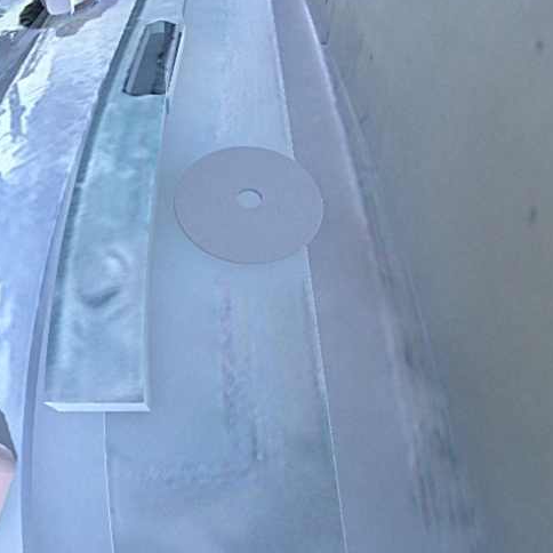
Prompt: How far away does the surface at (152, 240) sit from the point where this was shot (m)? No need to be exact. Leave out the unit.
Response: 0.23

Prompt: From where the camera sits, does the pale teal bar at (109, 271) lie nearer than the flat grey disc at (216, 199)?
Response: Yes

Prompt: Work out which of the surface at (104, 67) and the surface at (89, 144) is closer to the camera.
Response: surface at (89, 144)

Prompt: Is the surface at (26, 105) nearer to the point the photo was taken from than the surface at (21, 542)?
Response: No

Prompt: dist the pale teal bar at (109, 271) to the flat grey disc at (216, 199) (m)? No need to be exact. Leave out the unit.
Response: 0.09

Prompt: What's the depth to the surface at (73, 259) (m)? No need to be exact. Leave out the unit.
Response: 0.20

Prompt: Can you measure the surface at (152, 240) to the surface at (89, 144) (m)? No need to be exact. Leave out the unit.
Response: 0.08

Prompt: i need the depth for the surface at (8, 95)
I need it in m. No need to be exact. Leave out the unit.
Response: 0.29

